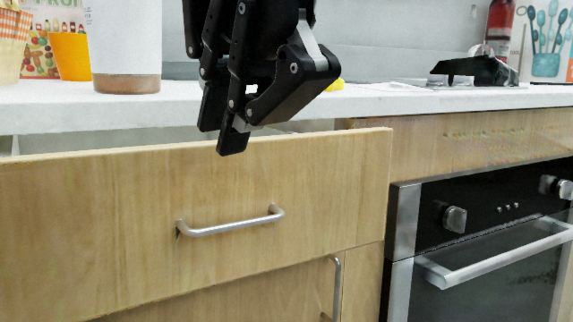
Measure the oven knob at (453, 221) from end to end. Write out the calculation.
Physical size ~ 4.2 cm
Endpoints: (451, 230), (459, 207)
Size in the image = sqrt((459 - 451)**2 + (230 - 207)**2) = 24 px
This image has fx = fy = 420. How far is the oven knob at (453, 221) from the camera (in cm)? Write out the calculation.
Depth = focal length * physical size / size in the image = 420 * 4.2 / 24 = 73.5 cm
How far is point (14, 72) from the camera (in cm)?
57.4
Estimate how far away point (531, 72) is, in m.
1.38
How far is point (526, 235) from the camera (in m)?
0.87
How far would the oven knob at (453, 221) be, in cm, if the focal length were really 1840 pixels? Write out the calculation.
Depth = focal length * physical size / size in the image = 1840 * 4.2 / 24 = 322.0 cm
